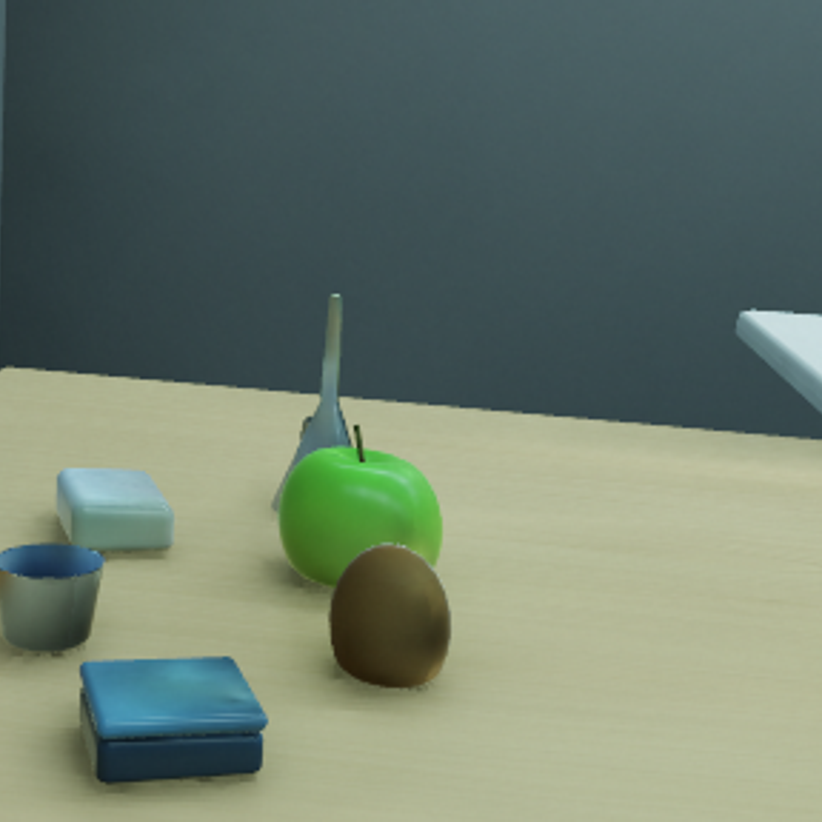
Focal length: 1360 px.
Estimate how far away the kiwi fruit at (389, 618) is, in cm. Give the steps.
True size ≈ 5.9 cm
Edge pixels: (389, 545), (389, 687)
Size in the image = 687 − 545 = 142 px
Distance from the camera = focal length × true size / size in the image = 1360 × 5.9 / 142 = 56.5 cm
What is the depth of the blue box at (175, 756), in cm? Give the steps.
True size ≈ 6.0 cm
Edge pixels: (83, 734), (245, 773)
Size in the image = √((245 − 83)² + (773 − 734)²) = 167 px
Distance from the camera = focal length × true size / size in the image = 1360 × 6.0 / 167 = 48.9 cm
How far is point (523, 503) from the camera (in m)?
0.879
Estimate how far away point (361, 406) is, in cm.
114.8
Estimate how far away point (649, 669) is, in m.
0.615
